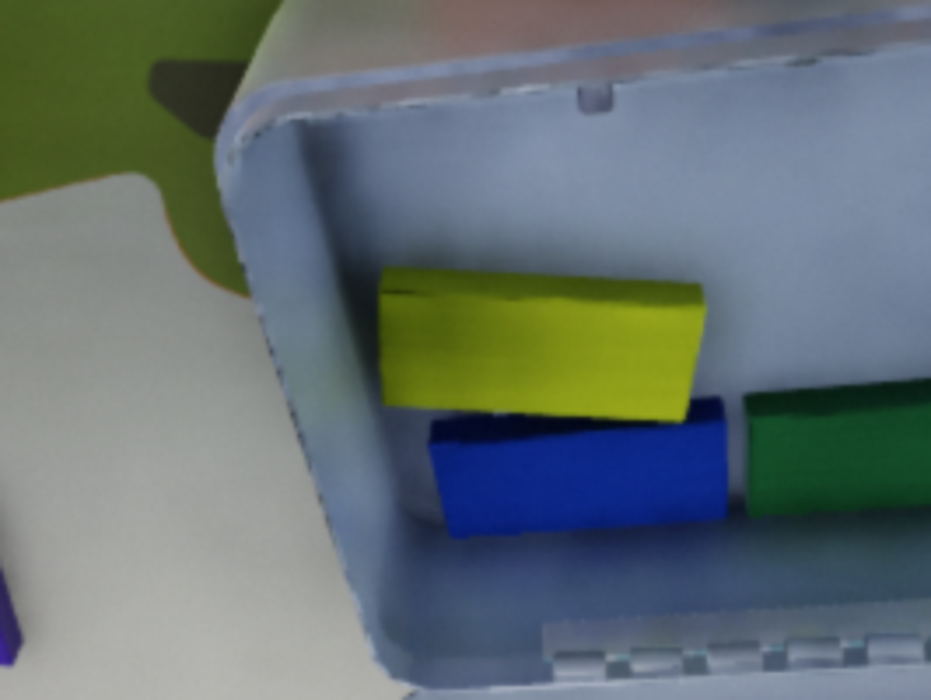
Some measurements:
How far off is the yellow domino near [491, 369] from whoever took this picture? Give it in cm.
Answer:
That's 16.1cm.
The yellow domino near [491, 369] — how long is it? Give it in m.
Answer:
My estimate is 0.045m.
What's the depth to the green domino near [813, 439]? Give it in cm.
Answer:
16.7cm or so.
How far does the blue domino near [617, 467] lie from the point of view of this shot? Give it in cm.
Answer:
That's 17.2cm.
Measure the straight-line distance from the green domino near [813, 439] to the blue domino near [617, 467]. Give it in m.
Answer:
Approximately 0.029m.
